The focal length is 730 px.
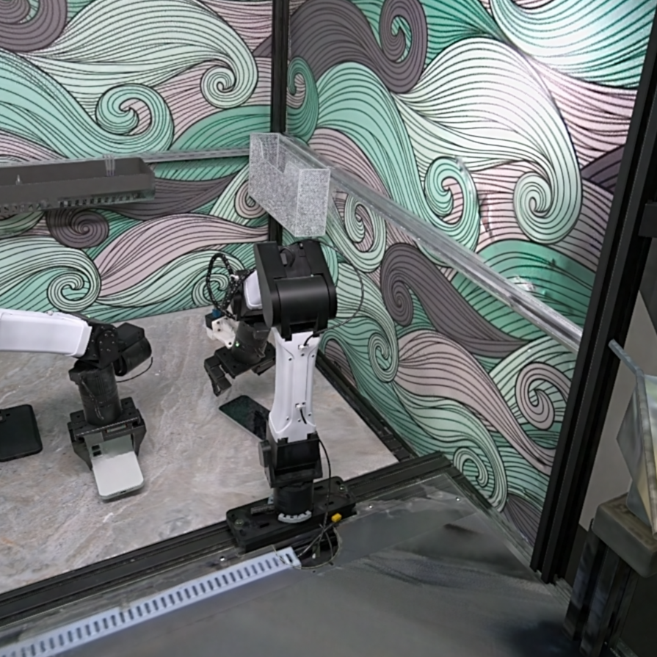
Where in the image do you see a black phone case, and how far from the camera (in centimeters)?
[17, 433], 134.8 centimeters

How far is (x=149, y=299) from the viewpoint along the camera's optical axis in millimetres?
1786

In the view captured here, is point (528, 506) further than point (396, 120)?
No

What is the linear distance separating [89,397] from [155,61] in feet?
2.458

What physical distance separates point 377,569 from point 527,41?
30.98 inches

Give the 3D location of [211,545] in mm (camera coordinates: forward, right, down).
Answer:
(1143, -176, 327)

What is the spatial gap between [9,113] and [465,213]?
93.0 centimetres

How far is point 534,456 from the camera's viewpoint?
1112 mm

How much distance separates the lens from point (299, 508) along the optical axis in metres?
1.145

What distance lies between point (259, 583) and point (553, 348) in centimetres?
54.0

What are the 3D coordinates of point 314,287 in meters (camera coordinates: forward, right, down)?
(0.977, -0.018, -0.056)

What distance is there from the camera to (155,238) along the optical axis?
1723 millimetres

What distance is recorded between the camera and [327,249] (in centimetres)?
162.8

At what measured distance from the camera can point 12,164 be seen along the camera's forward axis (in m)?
1.486

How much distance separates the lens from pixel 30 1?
1.382 metres

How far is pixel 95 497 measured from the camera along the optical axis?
1229 mm

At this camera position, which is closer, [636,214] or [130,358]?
[636,214]
